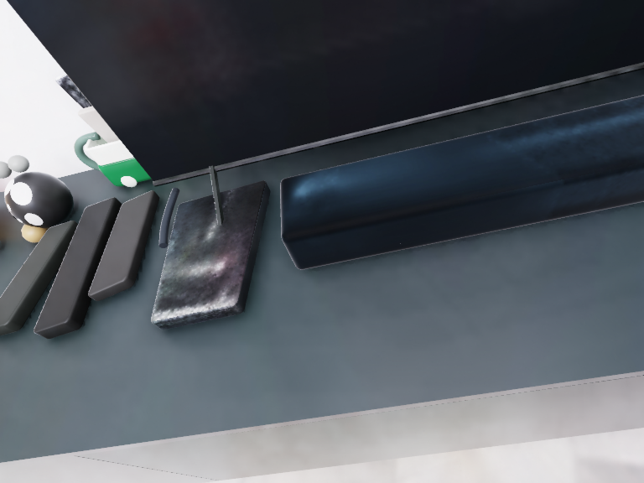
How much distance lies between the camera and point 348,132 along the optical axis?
442mm

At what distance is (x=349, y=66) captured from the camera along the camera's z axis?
0.38m

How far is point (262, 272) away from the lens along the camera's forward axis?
0.43 m

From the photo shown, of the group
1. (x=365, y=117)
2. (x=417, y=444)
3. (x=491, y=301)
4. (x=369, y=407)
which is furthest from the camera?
(x=417, y=444)

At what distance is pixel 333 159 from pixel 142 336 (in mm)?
321

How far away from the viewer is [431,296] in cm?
36.3

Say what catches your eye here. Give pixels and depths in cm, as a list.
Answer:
- black rounded figurine (36, 195): 51.4 cm
- dark grey remote (126, 243): 47.5 cm

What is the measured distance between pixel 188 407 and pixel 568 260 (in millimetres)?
387

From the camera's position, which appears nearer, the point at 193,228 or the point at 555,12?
the point at 555,12

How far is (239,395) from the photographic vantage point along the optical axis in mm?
348

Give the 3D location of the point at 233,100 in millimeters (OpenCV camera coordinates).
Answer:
(-94, -150, 396)

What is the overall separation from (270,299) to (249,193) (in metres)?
0.15

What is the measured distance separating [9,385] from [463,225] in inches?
20.36

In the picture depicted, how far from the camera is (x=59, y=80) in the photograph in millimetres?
480

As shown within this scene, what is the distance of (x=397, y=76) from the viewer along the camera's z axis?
1.285 ft

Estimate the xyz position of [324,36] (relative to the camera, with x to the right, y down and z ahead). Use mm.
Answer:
(2, -194, 353)

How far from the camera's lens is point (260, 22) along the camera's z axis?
338mm

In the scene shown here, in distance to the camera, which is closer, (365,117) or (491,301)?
(491,301)
